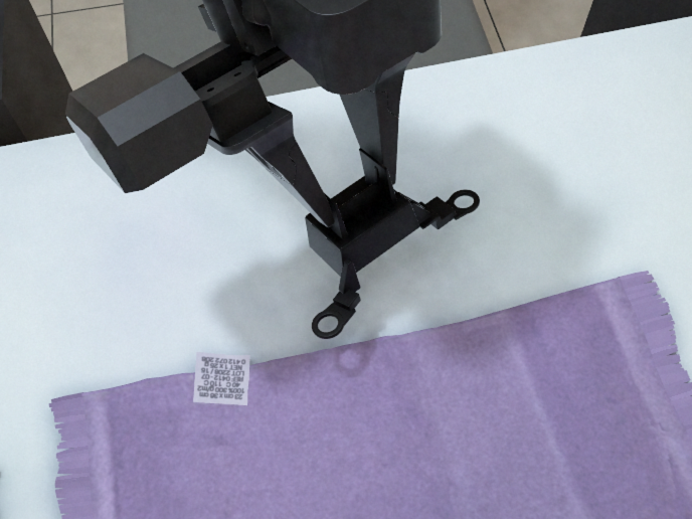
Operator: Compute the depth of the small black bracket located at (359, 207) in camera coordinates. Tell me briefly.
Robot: I'd say 35.7 centimetres.
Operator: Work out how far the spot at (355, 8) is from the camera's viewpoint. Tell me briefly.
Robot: I'd say 22.5 centimetres.
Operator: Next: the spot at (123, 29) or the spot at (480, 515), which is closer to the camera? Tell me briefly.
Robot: The spot at (480, 515) is nearer.
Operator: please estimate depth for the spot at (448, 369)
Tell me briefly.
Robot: That's 38.5 centimetres.
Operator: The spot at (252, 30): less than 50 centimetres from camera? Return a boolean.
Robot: true
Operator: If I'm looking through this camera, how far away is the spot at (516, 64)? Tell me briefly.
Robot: Maybe 48.8 centimetres.
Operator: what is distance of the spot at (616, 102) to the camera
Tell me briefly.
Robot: The camera is 47.2 centimetres from the spot at (616, 102).
